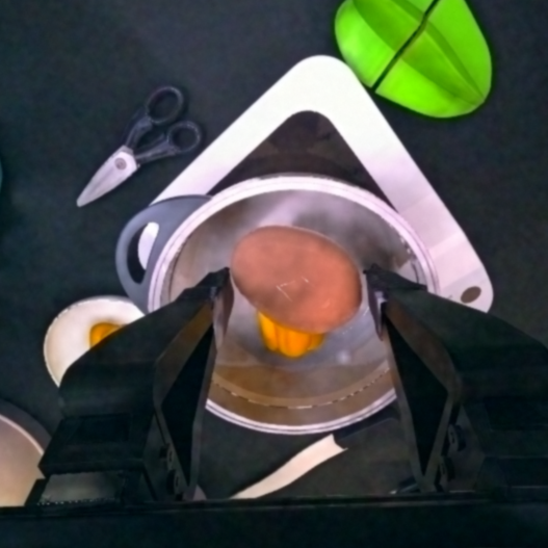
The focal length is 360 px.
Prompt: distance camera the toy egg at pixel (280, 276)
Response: around 13.0 cm

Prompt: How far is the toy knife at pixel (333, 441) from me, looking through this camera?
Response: around 28.1 cm

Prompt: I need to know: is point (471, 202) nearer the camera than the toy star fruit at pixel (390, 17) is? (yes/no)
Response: no

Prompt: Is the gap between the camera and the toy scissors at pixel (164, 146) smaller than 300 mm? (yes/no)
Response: yes

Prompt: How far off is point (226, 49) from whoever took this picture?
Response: around 18.9 cm

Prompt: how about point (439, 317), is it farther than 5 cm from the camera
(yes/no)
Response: yes

